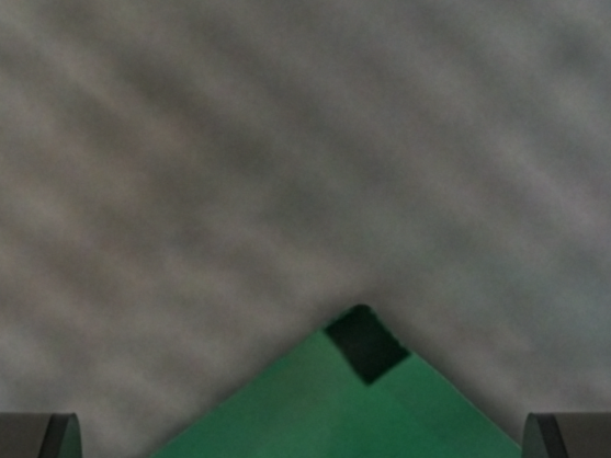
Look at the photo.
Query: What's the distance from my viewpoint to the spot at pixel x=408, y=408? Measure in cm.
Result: 16.3 centimetres
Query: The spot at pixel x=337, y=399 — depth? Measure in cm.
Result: 16.1 centimetres
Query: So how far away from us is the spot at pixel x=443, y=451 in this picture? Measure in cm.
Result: 16.6 centimetres
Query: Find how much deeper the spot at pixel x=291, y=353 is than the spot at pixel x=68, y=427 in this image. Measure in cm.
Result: 4.5 centimetres
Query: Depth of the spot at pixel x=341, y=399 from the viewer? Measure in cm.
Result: 16.1 centimetres
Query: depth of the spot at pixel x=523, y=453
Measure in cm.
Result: 12.1 centimetres
